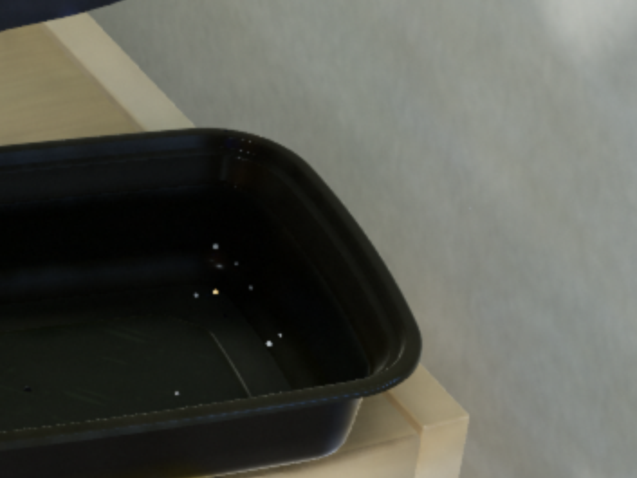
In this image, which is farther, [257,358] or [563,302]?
[563,302]

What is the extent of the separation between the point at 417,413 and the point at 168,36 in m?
0.396

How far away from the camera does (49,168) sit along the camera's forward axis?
148.5 cm

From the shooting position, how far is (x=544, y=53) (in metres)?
1.561

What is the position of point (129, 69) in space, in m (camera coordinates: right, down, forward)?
(-0.066, -0.060, 1.610)

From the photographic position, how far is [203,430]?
1.399 meters

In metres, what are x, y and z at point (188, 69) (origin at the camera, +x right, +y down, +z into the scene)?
(-0.051, -0.067, 1.809)

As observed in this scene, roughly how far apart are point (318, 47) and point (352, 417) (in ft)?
1.005

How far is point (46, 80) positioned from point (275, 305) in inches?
6.19

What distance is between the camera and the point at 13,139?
1.571 meters

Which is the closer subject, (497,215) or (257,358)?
(257,358)

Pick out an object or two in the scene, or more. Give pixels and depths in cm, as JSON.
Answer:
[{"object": "black tray", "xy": [195, 302], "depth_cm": 150.1}]

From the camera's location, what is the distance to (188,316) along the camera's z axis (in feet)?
4.899

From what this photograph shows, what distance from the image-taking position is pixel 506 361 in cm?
162.2

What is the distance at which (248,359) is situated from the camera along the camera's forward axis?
1477mm

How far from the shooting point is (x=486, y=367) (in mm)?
1635
